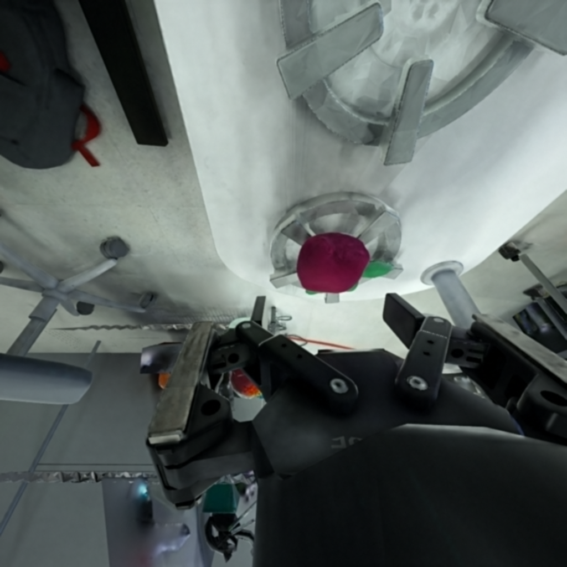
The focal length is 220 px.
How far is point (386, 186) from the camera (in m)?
0.182
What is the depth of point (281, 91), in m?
0.133
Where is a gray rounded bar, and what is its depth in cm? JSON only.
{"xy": [63, 383], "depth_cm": 61.8}
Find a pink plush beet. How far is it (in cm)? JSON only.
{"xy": [316, 271], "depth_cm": 15.5}
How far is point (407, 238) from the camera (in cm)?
22.7
